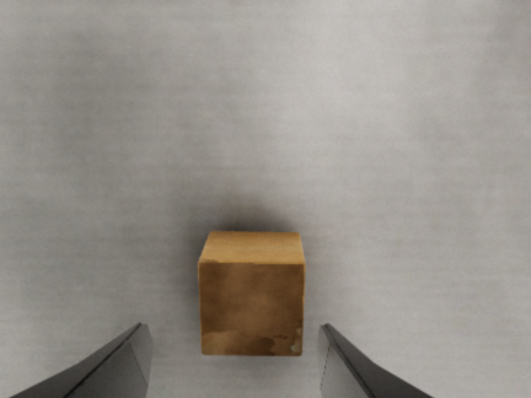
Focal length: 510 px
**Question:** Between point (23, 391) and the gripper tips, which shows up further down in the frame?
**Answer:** point (23, 391)

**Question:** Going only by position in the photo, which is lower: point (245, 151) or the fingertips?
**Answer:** the fingertips

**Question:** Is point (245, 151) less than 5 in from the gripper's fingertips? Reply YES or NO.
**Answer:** YES

